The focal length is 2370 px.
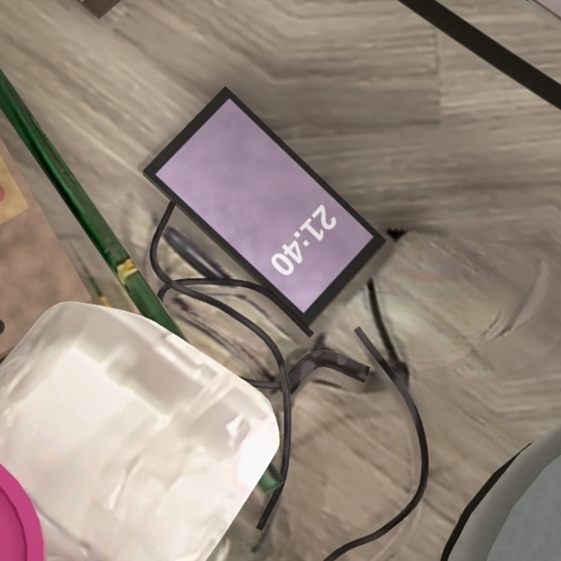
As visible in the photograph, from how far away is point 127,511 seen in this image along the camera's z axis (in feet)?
4.826

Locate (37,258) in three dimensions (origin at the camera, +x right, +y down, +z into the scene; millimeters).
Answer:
(-165, -15, 1612)

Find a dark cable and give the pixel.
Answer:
(336, 358)

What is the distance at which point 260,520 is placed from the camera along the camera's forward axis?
5.175ft

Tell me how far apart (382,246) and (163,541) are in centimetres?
28.1

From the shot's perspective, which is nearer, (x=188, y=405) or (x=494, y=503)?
(x=494, y=503)

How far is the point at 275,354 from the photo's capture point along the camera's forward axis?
158.9 cm

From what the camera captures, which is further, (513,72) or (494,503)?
(513,72)

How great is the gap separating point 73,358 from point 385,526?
0.786 ft

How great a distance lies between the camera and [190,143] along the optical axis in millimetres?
1635

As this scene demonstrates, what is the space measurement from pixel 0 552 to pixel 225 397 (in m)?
0.233

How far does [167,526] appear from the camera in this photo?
1.470 m

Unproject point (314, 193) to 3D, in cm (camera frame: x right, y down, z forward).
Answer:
(2.4, -6.0, 162.9)

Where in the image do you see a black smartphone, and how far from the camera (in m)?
[245, 155], 1.634 m

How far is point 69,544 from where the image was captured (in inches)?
57.73

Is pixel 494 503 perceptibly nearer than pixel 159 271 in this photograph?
Yes

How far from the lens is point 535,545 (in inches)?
52.43

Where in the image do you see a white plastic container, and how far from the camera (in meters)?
(168, 445), 1.481 meters

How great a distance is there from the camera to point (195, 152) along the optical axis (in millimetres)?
1634

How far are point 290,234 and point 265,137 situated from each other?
0.233ft
